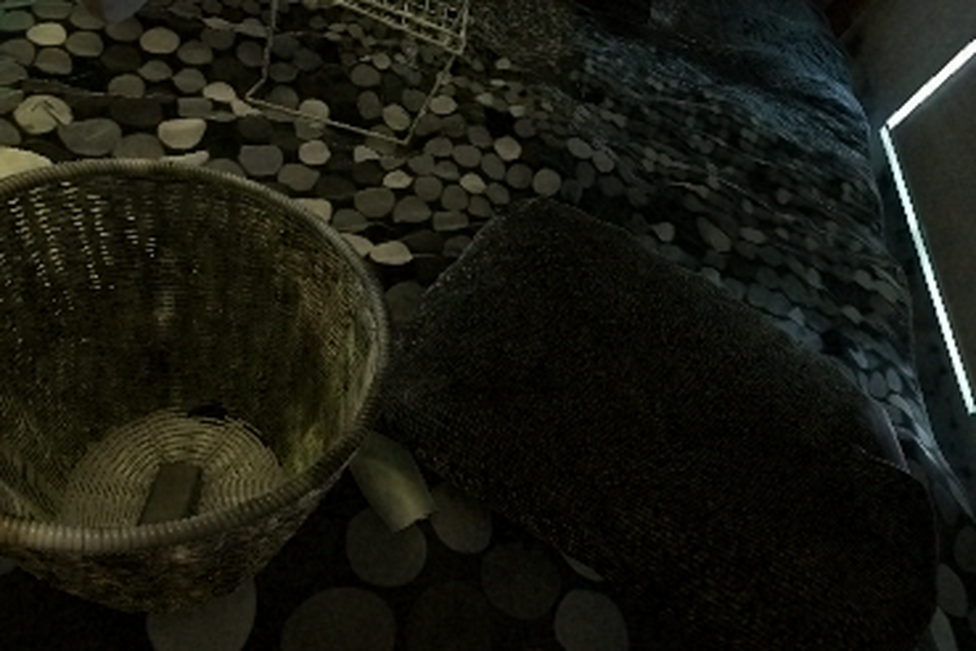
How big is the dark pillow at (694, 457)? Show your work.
True size: about 59.0 cm
Endpoints: (434, 283), (933, 617)
Apparent size = sqrt((933 - 434)^2 + (617 - 283)^2) = 600 px
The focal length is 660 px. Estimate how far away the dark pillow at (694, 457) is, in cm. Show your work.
Depth = focal length * true size / apparent size = 660 * 59.0 / 600 = 64.9 cm
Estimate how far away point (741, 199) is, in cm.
117.4
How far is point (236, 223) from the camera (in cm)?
51.0
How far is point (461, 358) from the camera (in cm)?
64.6
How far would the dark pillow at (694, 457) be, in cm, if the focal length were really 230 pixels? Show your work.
Depth = focal length * true size / apparent size = 230 * 59.0 / 600 = 22.6 cm
